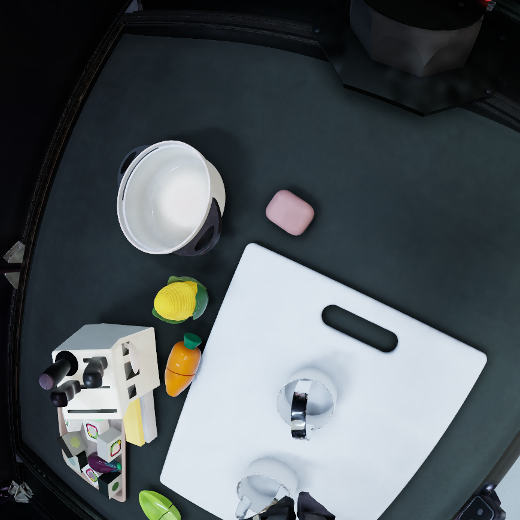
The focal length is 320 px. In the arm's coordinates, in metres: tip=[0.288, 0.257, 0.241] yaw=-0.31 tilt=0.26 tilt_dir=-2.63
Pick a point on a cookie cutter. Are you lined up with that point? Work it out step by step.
Cookie cutter: pixel (247, 490)
Spot straight below the gripper: (326, 394)
Offset right in the image ≈ -0.089 m
Offset up in the image ≈ -0.134 m
Image right, in the arm's axes = (cos(yaw), sin(yaw)) = (cos(-0.31), sin(-0.31)) = (0.952, -0.305)
Image up, in the arm's axes = (-sin(yaw), cos(yaw)) = (0.305, 0.952)
Move = offset right × image right + offset up × image up = -0.089 × (0.952, -0.305) + (-0.134) × (0.305, 0.952) = (-0.126, -0.100) m
Target = tip + move = (0.288, 0.257) + (-0.126, -0.100) = (0.162, 0.157) m
Length of the move = √((-0.126)² + (-0.100)²) = 0.161 m
Lined up (within 0.02 m)? 0.161 ≥ 0.02, so no
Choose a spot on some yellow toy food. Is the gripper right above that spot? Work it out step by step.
Yellow toy food: pixel (191, 294)
Spot straight below the gripper: (326, 394)
Offset right in the image ≈ -0.126 m
Offset up in the image ≈ 0.105 m
Image right, in the arm's axes = (cos(yaw), sin(yaw)) = (cos(-0.31), sin(-0.31)) = (0.952, -0.305)
Image up, in the arm's axes = (-sin(yaw), cos(yaw)) = (0.305, 0.952)
Move = offset right × image right + offset up × image up = -0.126 × (0.952, -0.305) + 0.105 × (0.305, 0.952) = (-0.088, 0.138) m
Target = tip + move = (0.288, 0.257) + (-0.088, 0.138) = (0.200, 0.395) m
Length of the move = √((-0.088)² + 0.138²) = 0.164 m
Lined up (within 0.02 m)? 0.164 ≥ 0.02, so no
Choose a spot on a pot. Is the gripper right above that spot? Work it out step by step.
Pot: pixel (173, 203)
Spot straight below the gripper: (326, 394)
Offset right in the image ≈ -0.175 m
Offset up in the image ≈ 0.202 m
Image right, in the arm's axes = (cos(yaw), sin(yaw)) = (cos(-0.31), sin(-0.31)) = (0.952, -0.305)
Image up, in the arm's axes = (-sin(yaw), cos(yaw)) = (0.305, 0.952)
Move = offset right × image right + offset up × image up = -0.175 × (0.952, -0.305) + 0.202 × (0.305, 0.952) = (-0.105, 0.246) m
Target = tip + move = (0.288, 0.257) + (-0.105, 0.246) = (0.183, 0.503) m
Length of the move = √((-0.105)² + 0.246²) = 0.267 m
Lined up (within 0.02 m)? 0.267 ≥ 0.02, so no
